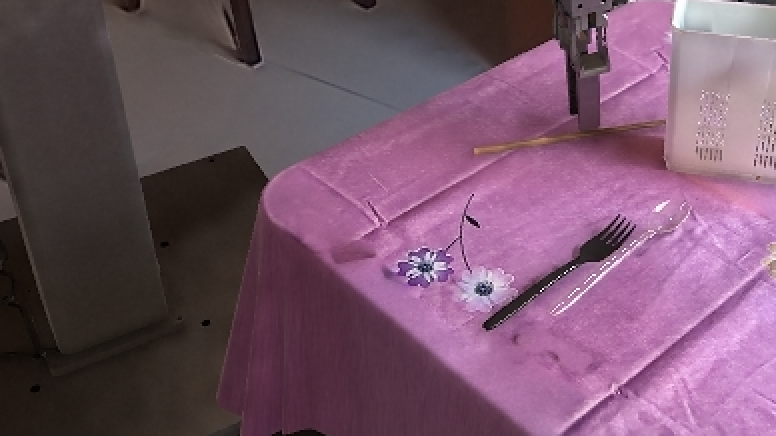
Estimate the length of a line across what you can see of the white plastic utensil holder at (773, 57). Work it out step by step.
True span ≈ 17.1 cm
Edge pixels: (740, 179), (758, 4)
Span in pixels = √((758 - 740)² + (179 - 4)²) = 176 px
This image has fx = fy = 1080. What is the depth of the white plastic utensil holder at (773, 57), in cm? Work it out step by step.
Distance = focal length · true span / span in pixels = 1080 · 17.1 / 176 = 104.9 cm
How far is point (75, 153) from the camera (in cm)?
125.8
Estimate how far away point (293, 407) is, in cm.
104.9
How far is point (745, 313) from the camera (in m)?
0.889
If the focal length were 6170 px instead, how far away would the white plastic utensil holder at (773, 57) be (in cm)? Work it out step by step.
Distance = focal length · true span / span in pixels = 6170 · 17.1 / 176 = 599.5 cm
